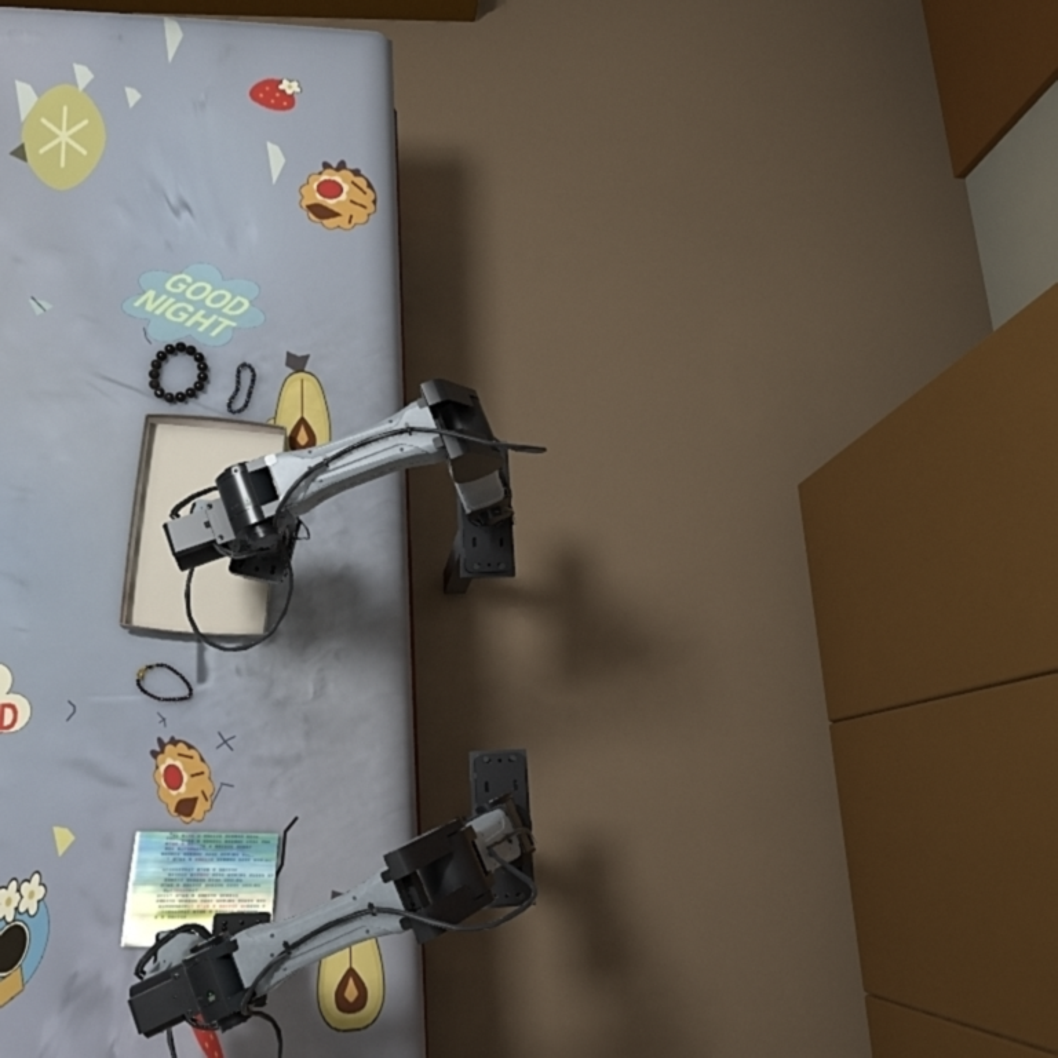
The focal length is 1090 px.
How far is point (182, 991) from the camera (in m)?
1.116
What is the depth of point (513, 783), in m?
1.512
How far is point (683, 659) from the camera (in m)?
2.149
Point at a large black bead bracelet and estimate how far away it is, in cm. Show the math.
Location: (154, 375)
Edge pixels: (178, 341), (178, 401)
Size in pixels = 401 - 341 = 60 px
True size ≈ 9.1 cm
Depth = focal length · true size / size in pixels = 1090 · 9.1 / 60 = 165.3 cm
